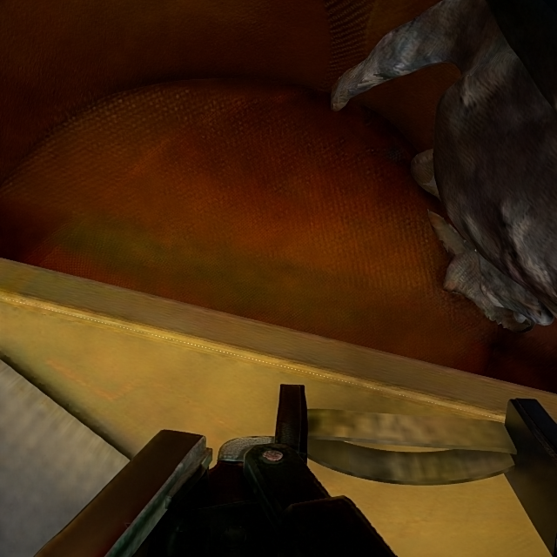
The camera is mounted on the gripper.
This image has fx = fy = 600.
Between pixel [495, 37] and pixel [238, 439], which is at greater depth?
pixel [495, 37]
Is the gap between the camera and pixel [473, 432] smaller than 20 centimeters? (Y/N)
Y
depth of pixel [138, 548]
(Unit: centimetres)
about 9.3 centimeters
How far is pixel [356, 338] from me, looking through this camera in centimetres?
about 53.5 centimeters
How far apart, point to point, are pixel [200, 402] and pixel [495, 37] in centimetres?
about 17.7 centimeters
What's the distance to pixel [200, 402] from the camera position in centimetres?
about 22.0 centimeters
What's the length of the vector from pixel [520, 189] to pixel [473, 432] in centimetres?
about 10.9 centimeters
